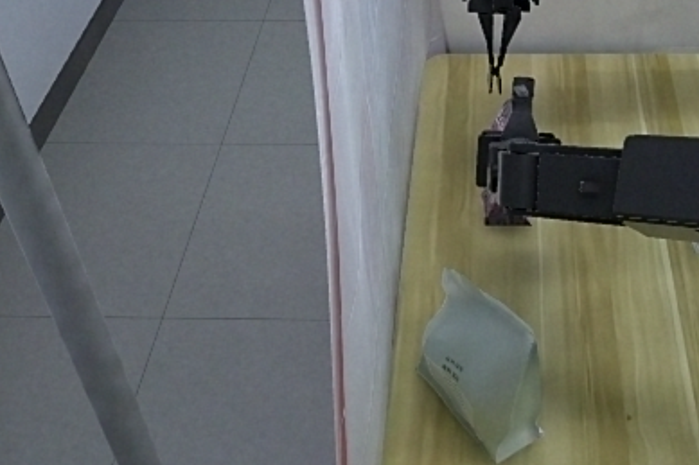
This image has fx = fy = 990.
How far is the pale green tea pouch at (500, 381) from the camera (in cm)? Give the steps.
Real span ≈ 18.3 cm
Edges: (440, 308), (544, 434)
Span in pixels = √((544 − 440)² + (434 − 308)²) = 163 px
Distance = focal length × real span ÷ span in pixels = 990 × 18.3 ÷ 163 = 111.1 cm
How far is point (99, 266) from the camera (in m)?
2.334
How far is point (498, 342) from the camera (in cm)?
101.7
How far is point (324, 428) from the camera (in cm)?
198.0
